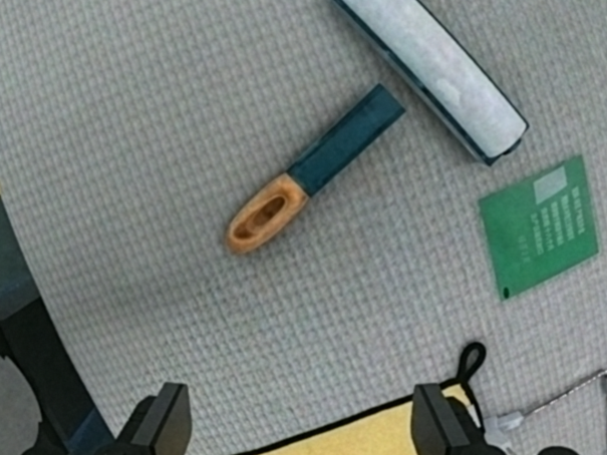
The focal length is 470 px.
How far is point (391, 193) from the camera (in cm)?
34.5
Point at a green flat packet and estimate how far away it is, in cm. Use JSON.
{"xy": [522, 235], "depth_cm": 34.0}
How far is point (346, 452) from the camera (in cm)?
36.3
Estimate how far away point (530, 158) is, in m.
0.340
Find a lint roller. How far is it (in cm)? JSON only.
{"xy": [415, 26], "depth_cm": 28.4}
